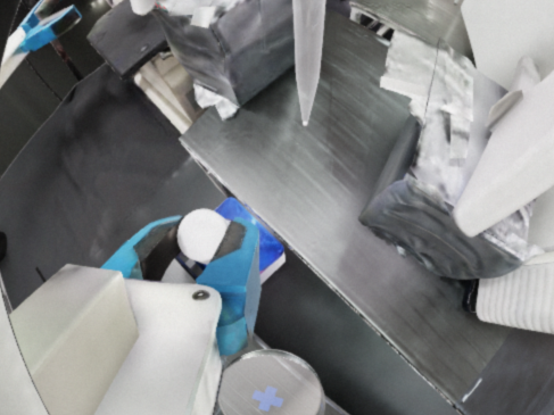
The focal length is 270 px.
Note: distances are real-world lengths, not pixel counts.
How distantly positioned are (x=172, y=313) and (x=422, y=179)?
0.124 metres

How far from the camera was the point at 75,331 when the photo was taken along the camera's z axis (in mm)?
45

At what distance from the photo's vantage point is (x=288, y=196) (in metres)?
0.232

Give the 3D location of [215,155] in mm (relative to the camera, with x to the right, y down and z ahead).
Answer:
(-57, -49, 245)

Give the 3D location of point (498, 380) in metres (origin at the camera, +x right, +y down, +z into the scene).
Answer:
(0.236, 0.173, 0.174)

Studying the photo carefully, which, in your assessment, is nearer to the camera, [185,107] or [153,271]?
[153,271]

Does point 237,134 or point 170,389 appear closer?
point 170,389

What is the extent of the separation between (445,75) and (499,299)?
0.486 feet

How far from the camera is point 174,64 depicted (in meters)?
0.316

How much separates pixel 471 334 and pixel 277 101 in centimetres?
29.6

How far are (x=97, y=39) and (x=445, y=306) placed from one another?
528mm

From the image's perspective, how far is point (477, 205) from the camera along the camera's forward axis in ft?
0.304

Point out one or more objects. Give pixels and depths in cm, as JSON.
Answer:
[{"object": "clear petri dish", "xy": [277, 398], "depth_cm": 18.4}]

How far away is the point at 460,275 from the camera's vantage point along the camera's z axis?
0.532 ft

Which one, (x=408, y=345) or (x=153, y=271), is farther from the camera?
(x=408, y=345)

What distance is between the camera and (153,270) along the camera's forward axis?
0.480 ft

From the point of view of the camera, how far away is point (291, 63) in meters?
0.253

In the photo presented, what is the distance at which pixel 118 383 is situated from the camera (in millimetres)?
57
